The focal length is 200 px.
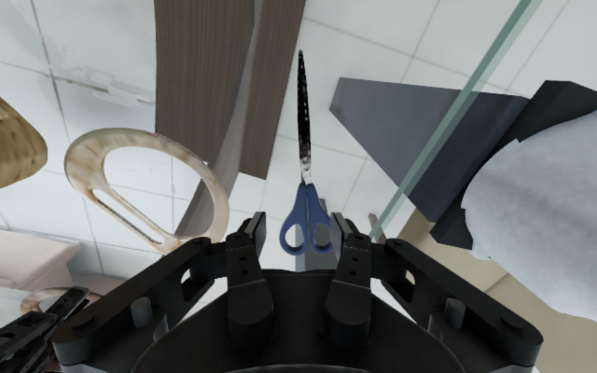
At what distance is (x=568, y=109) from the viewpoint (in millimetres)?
163

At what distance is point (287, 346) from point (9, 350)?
12.37 inches

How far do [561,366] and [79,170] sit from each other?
1283mm

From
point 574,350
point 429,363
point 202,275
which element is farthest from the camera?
point 574,350

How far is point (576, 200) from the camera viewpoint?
13.8 cm

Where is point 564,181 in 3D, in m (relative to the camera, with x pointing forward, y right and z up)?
(0.146, 0.191, 0.004)

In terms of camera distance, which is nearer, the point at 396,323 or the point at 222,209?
the point at 396,323

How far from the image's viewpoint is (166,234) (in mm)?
238

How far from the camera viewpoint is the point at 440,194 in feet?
0.759

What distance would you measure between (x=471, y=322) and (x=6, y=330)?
37.7cm

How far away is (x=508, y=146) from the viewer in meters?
0.180

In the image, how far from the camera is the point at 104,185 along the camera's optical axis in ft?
0.676

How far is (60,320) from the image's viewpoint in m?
0.241

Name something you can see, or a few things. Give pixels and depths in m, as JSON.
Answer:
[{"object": "scissors", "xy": [300, 208], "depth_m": 0.217}, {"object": "marbled ring handle", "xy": [89, 158], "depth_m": 0.192}]

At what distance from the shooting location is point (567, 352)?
644 millimetres

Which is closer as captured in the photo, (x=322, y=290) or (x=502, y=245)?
(x=322, y=290)

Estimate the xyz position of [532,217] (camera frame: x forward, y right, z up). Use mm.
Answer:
(157, 180, -24)

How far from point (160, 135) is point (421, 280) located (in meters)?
0.217
